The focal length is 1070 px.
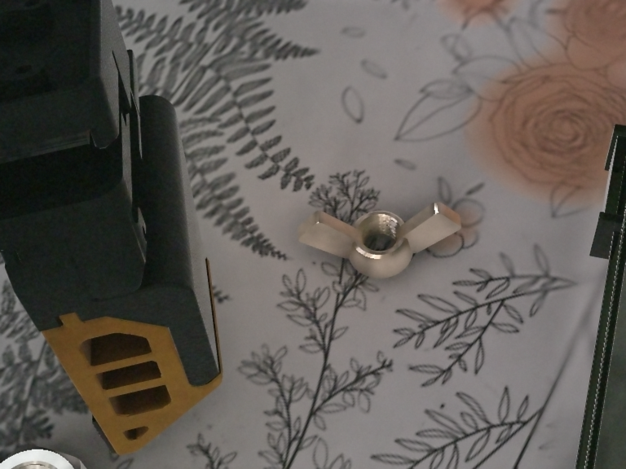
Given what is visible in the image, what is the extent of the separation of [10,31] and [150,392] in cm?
7.6

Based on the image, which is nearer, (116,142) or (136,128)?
(116,142)

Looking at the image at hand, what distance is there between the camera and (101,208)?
0.152 m

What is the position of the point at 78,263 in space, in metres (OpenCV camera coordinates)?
(-0.034, 0.004, 0.157)

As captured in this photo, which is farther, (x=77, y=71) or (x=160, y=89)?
(x=160, y=89)

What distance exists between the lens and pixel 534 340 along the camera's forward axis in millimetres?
249

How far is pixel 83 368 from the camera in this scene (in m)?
0.184

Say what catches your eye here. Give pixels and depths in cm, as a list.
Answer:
- nut [412, 232]: 25.4 cm

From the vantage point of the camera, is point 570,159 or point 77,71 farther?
point 570,159

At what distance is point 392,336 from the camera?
25.2 centimetres

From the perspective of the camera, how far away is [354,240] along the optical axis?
0.256 m

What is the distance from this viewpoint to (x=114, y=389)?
0.194 meters

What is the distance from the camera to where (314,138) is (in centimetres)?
28.6

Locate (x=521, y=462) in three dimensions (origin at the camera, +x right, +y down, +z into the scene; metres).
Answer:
(0.045, 0.050, 0.233)

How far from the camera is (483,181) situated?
0.274m

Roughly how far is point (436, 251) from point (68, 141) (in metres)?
0.130

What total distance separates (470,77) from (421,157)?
30 mm

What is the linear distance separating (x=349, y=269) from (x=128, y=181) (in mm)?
112
